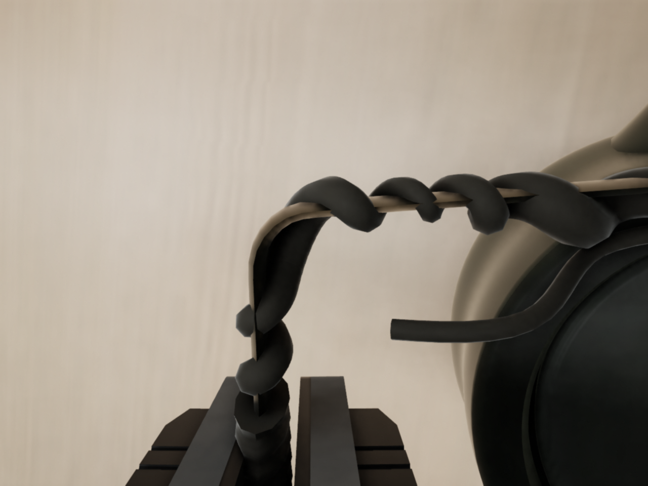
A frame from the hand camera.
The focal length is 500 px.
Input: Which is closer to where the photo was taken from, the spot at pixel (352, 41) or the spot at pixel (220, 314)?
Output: the spot at pixel (352, 41)
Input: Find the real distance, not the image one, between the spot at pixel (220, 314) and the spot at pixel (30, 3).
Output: 16.3 centimeters
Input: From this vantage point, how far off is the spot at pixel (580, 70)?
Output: 15.6 centimeters
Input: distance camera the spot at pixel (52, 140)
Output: 22.8 centimeters
